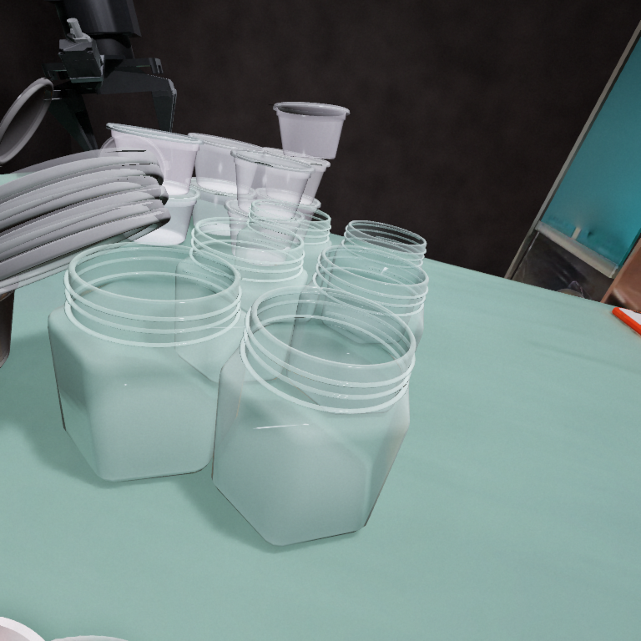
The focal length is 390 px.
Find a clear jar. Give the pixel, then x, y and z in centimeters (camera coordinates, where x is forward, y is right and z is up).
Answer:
(323,355), at (16.3, 0.1, -1.5)

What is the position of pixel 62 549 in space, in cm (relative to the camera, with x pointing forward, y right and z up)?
(11.1, -7.4, -6.5)

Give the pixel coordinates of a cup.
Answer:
[318, 142]

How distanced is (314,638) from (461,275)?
0.412 meters

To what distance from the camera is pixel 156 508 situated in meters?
0.128

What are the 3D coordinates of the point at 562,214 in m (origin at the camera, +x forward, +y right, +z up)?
(0.834, 0.519, 0.226)

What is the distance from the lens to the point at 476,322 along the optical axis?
1.086ft

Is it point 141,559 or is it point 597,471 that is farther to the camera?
point 597,471

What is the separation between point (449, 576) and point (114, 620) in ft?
0.325

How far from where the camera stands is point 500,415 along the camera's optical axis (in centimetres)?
21.6

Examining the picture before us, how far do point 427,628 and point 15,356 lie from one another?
0.196 metres

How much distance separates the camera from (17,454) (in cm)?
13.4

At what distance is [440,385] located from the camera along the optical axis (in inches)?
9.08

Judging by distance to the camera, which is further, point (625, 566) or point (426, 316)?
point (426, 316)

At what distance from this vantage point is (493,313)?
1.182ft

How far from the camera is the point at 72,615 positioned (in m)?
0.098

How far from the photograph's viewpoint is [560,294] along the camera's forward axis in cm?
46.9

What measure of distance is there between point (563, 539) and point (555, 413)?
0.095 m

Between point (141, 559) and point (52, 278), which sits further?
point (52, 278)
